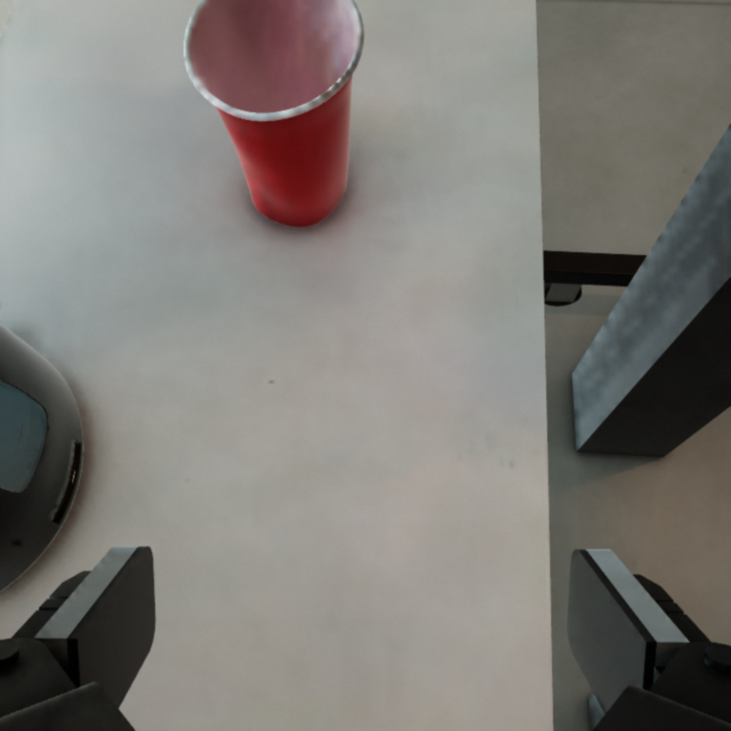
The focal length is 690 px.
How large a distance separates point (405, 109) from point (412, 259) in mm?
122

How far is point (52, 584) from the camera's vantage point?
1.185 ft

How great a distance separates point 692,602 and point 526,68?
873 millimetres

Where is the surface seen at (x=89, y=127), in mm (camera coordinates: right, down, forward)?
(-193, -167, 486)

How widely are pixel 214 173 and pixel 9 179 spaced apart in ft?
0.458

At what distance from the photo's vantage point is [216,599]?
14.03 inches

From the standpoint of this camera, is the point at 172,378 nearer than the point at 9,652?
No

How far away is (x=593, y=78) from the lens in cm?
146.6

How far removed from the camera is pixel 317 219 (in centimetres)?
44.2

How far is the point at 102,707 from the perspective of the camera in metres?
0.079

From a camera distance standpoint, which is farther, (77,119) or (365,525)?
(77,119)

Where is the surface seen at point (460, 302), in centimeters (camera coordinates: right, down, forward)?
(5.8, -3.9, 42.2)

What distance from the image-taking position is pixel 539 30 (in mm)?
1526

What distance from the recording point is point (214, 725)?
0.333 metres

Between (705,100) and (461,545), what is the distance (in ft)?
4.623

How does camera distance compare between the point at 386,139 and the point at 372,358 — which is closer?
the point at 372,358

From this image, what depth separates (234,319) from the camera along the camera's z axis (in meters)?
0.422

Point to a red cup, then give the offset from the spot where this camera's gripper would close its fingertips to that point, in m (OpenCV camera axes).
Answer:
(296, 116), offset (-0.034, -0.169, 0.195)
